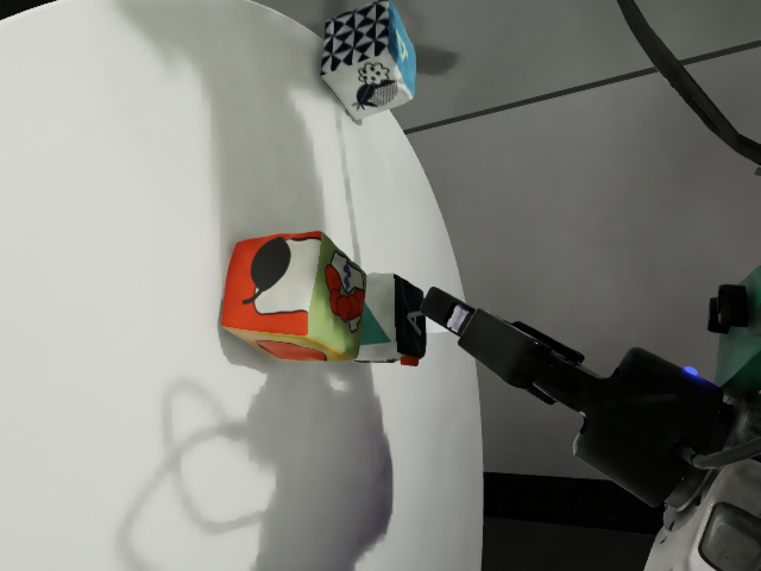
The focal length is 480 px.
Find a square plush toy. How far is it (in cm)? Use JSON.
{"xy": [308, 283], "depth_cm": 31.9}
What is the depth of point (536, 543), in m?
1.25
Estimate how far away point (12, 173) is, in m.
0.23
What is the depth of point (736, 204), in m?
1.02
